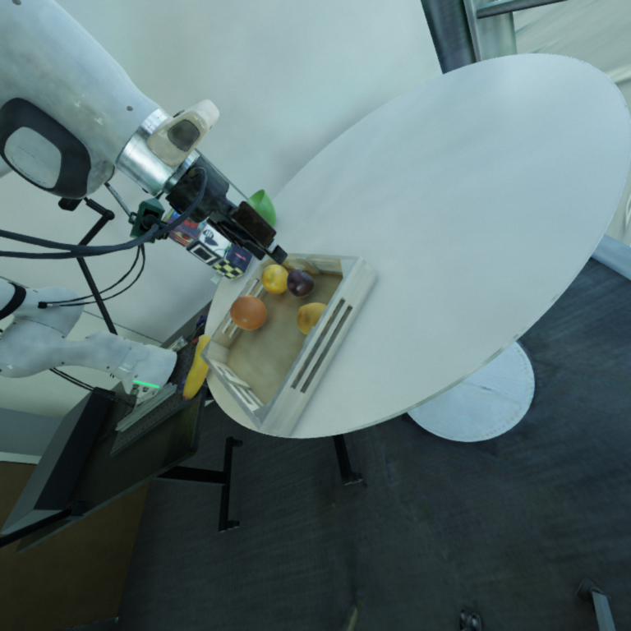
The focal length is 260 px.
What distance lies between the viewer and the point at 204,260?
74.2 centimetres

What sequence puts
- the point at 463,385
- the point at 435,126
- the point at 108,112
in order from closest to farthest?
the point at 108,112
the point at 435,126
the point at 463,385

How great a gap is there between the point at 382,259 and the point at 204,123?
11.73 inches

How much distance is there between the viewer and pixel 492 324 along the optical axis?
0.886ft

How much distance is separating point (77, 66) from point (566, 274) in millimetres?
500

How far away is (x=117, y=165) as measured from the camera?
0.289 meters

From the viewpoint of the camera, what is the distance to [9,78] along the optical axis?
23.2 centimetres

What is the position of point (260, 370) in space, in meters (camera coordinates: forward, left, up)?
(0.477, 0.104, -0.104)

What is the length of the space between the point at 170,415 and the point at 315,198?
0.766 m

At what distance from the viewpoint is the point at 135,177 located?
0.297 meters

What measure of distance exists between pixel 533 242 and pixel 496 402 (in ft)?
3.527

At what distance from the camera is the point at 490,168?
0.377 meters

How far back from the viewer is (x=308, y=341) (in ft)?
1.170

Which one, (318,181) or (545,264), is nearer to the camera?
(545,264)

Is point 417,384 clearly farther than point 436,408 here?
No

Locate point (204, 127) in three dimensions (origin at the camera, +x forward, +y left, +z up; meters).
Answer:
(0.270, 0.118, 0.199)

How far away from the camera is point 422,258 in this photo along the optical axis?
1.224 ft
